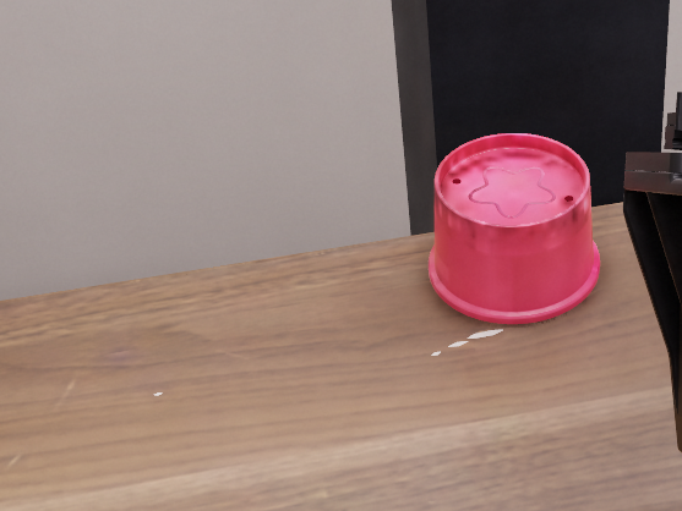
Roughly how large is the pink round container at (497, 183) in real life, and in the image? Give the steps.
Actual size: about 7.7 cm
Edge pixels: (514, 133), (514, 323)
Size in the image = 323 - 133 = 190 px
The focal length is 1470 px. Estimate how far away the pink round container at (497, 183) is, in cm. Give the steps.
Depth = focal length * actual size / size in the image = 1470 * 7.7 / 190 = 59.6 cm
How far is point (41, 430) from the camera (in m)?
0.517
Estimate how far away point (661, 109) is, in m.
0.887
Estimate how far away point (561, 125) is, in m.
0.875
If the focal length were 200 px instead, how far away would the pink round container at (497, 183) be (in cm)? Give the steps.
Depth = focal length * actual size / size in the image = 200 * 7.7 / 190 = 8.1 cm
